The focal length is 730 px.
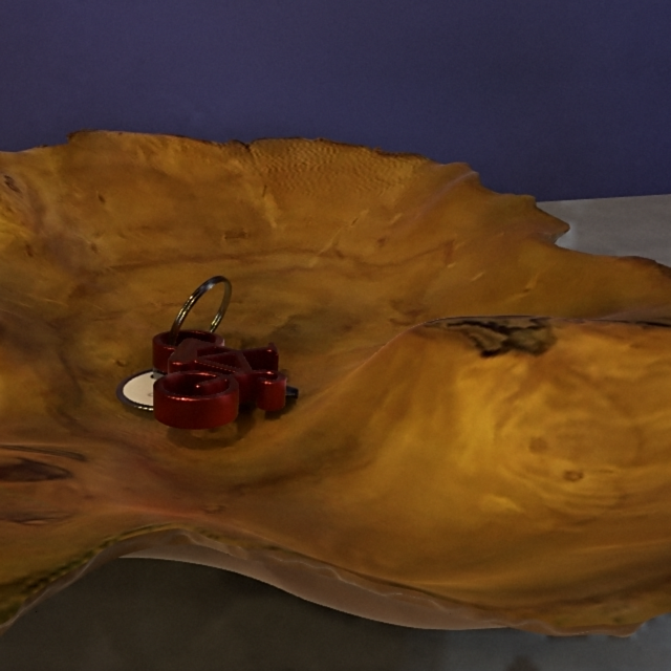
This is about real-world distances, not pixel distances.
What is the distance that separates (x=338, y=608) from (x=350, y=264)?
19.2 cm

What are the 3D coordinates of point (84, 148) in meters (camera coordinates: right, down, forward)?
(-0.107, -0.080, 0.313)

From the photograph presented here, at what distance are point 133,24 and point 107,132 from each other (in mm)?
75

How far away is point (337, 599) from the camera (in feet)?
0.320

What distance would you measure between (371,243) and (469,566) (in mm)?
191

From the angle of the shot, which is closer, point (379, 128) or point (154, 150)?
point (154, 150)

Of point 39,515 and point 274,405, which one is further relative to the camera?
point 274,405

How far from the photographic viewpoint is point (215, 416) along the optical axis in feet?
0.541

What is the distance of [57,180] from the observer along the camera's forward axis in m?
0.297

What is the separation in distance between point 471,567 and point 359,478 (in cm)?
3.7

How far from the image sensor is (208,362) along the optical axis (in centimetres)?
18.7

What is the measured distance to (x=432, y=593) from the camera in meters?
0.077

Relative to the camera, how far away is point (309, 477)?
0.150m

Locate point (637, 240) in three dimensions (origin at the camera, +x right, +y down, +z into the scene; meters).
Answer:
(0.154, -0.048, 0.374)

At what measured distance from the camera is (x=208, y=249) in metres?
0.300

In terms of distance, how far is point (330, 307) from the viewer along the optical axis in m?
0.255

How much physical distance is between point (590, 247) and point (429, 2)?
0.164 m

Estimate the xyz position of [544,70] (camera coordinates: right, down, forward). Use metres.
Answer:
(0.125, -0.159, 0.440)

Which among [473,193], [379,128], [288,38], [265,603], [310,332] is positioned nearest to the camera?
[265,603]

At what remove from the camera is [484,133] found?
44.5 centimetres

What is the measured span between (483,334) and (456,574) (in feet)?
0.199

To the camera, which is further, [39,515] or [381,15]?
[381,15]

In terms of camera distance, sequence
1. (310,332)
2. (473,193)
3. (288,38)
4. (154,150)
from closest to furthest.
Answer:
1. (310,332)
2. (473,193)
3. (154,150)
4. (288,38)
